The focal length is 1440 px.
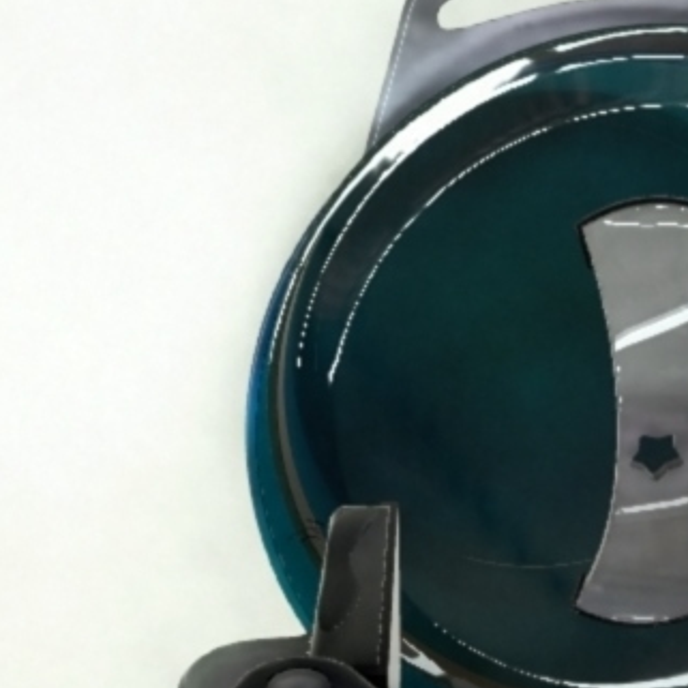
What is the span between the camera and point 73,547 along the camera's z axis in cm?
30.1

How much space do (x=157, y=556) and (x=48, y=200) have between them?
3.00 inches

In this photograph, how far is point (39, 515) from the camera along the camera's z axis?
30.0cm

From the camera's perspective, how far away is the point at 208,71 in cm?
28.5

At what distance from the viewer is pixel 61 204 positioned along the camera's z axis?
289mm

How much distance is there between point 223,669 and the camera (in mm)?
130

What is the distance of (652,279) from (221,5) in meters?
0.125

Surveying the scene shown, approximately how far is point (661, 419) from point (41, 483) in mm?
150

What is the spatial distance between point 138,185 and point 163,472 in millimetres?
59

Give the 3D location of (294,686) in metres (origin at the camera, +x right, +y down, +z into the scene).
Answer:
(-0.004, 0.028, 0.116)

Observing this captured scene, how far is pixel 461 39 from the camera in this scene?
0.206 m

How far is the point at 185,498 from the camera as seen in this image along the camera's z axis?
299mm

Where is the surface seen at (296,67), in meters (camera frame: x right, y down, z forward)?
(-0.009, -0.054, 0.285)

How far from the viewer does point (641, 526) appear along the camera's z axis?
200 mm

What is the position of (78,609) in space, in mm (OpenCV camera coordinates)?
(-56, 56, 303)

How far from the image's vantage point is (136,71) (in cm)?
28.5
